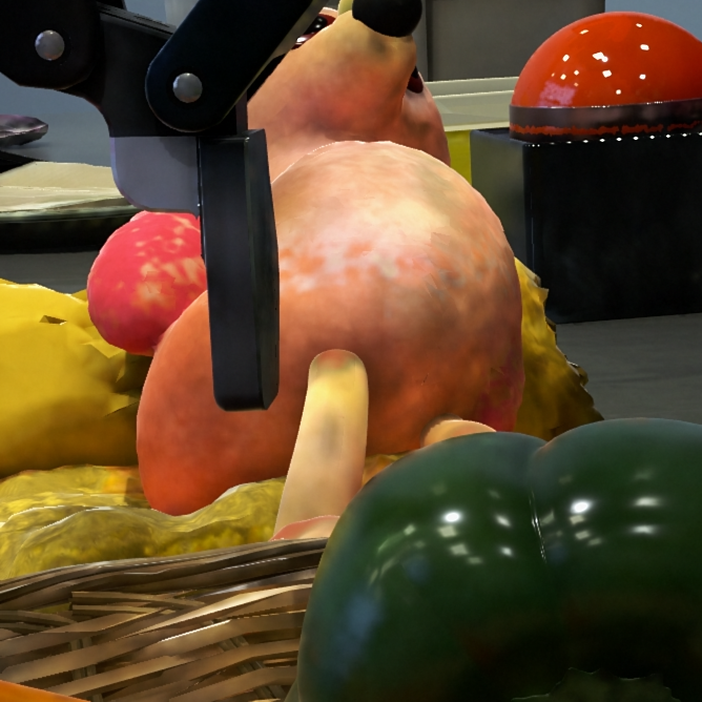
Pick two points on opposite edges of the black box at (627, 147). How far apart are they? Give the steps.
True size ≈ 12.3 cm
Edges: (617, 11), (641, 317)
Size in pixels = √((641 - 617)² + (317 - 11)²) = 307 px
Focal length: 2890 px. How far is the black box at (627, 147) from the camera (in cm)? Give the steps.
Distance = focal length × true size / size in pixels = 2890 × 12.3 / 307 = 115.8 cm
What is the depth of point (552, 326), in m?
0.776
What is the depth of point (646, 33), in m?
1.139
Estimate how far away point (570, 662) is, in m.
0.357
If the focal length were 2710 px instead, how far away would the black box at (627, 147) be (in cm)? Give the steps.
Distance = focal length × true size / size in pixels = 2710 × 12.3 / 307 = 108.6 cm
